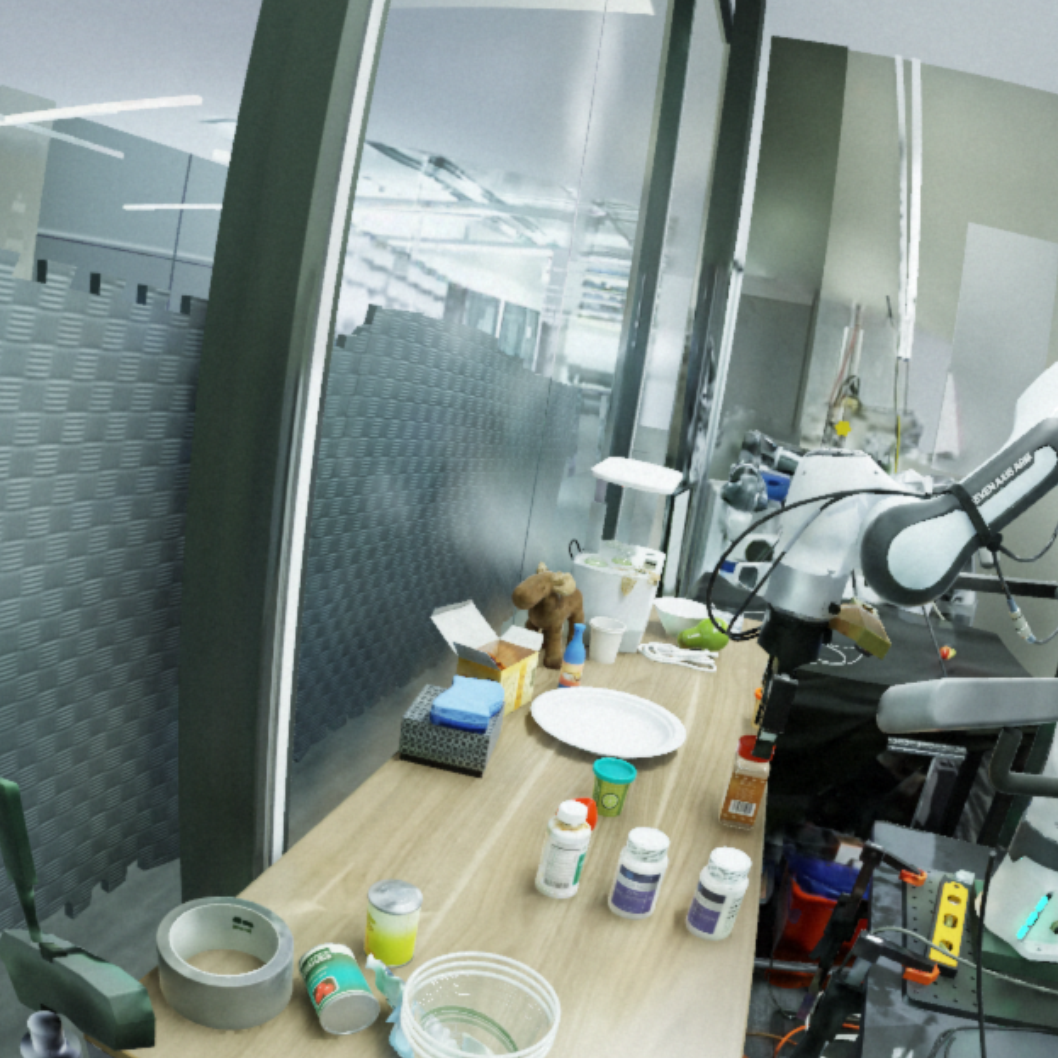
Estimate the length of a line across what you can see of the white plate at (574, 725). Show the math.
Real size ≈ 21.6 cm
Edges: (531, 707), (686, 738)
Size in the image = √((686 − 531)² + (738 − 707)²) = 158 px
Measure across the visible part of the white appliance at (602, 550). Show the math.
Real size ≈ 18.5 cm
Edges: (568, 543), (663, 565)
Size in the image = √((663 − 568)² + (565 − 543)²) = 98 px
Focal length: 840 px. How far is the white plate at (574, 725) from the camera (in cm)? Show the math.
Distance = focal length × real size ÷ size in the image = 840 × 21.6 ÷ 158 = 114.8 cm
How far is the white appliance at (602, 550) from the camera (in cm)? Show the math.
Distance = focal length × real size ÷ size in the image = 840 × 18.5 ÷ 98 = 158.6 cm
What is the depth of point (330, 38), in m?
0.60
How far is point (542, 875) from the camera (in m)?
0.74
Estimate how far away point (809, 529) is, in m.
0.82
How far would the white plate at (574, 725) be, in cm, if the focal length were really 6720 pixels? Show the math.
Distance = focal length × real size ÷ size in the image = 6720 × 21.6 ÷ 158 = 918.7 cm
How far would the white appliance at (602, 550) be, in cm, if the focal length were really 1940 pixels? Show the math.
Distance = focal length × real size ÷ size in the image = 1940 × 18.5 ÷ 98 = 366.2 cm
